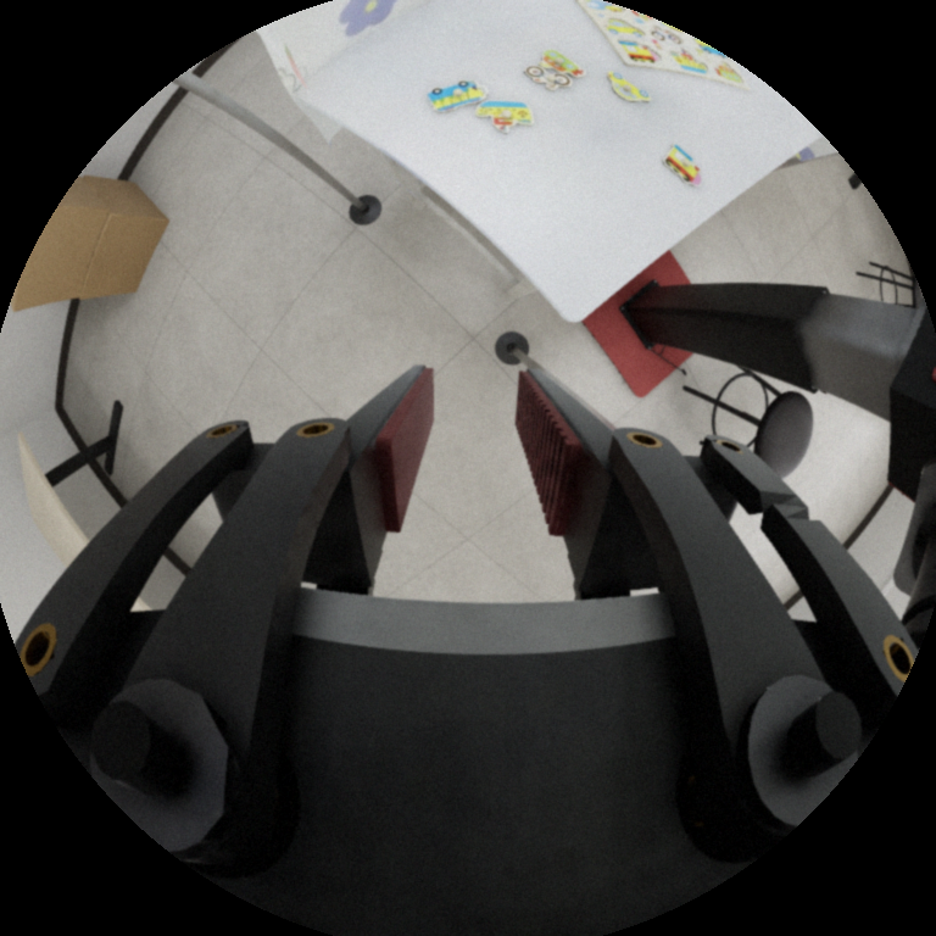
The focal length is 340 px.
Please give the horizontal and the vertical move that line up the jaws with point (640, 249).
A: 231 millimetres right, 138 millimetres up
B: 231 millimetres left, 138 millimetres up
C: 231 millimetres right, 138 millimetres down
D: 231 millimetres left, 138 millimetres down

A

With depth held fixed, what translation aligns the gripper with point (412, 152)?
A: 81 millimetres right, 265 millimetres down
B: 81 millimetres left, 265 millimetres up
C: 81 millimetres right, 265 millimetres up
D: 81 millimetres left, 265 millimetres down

B

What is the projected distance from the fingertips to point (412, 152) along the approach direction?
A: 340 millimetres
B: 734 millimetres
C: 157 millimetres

A

